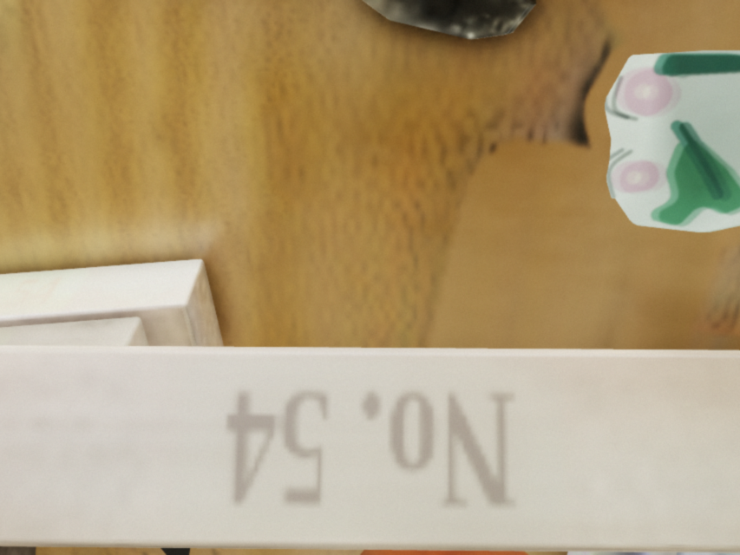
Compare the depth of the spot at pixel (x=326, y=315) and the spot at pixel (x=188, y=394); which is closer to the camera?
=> spot at pixel (x=188, y=394)
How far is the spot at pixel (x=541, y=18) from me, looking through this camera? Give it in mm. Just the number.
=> 118
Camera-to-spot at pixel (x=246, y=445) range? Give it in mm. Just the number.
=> 61
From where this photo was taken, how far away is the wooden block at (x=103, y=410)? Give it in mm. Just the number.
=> 62
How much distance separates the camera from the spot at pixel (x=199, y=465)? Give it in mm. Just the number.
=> 61
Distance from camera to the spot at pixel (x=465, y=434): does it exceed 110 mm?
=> Nope.
